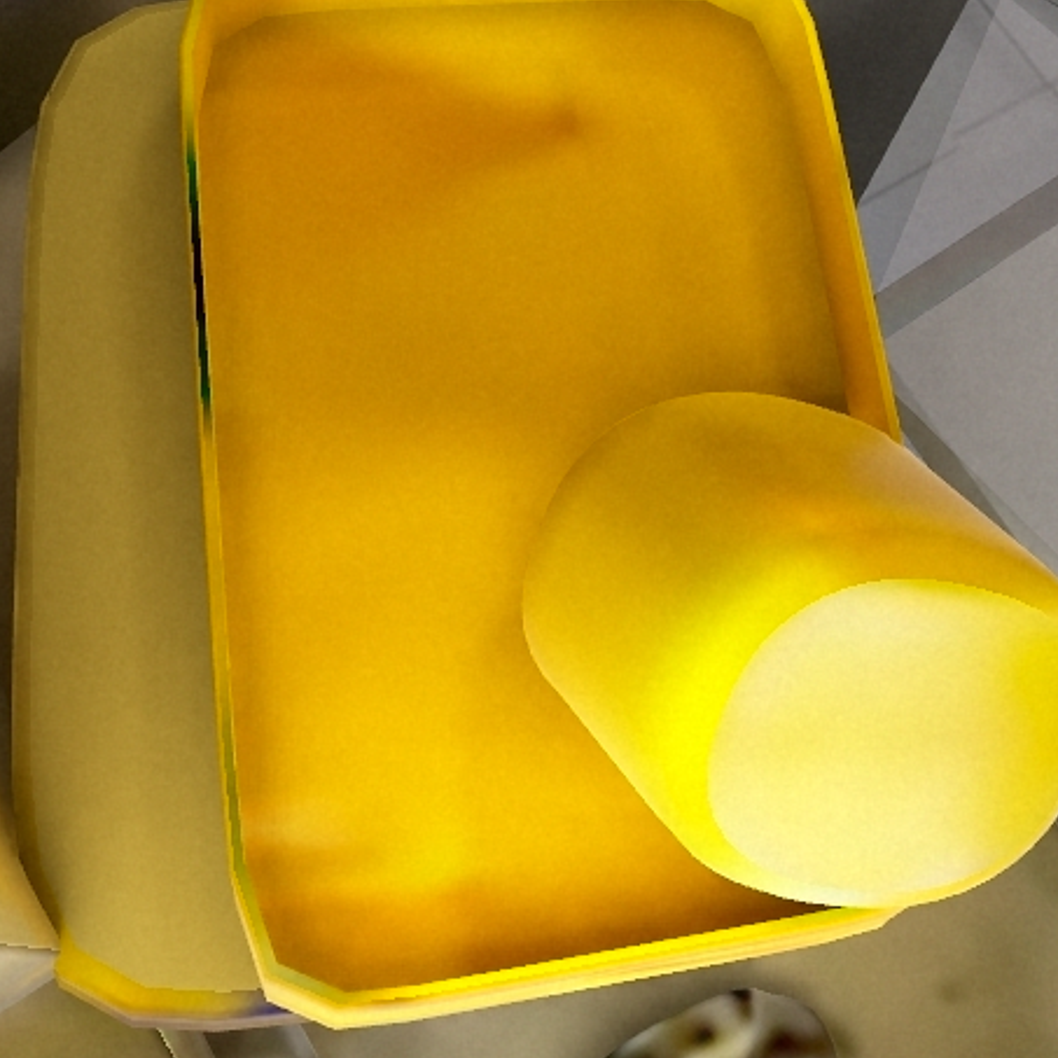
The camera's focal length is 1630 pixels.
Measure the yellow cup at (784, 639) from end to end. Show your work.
Physical span: about 9.1 cm
Opposite edges: (574, 461), (1031, 847)
Span in pixels = sqrt((1031 - 574)^2 + (847 - 461)^2) = 598 px
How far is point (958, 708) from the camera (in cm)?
23.2
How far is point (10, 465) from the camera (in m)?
0.364
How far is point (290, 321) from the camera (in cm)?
29.1
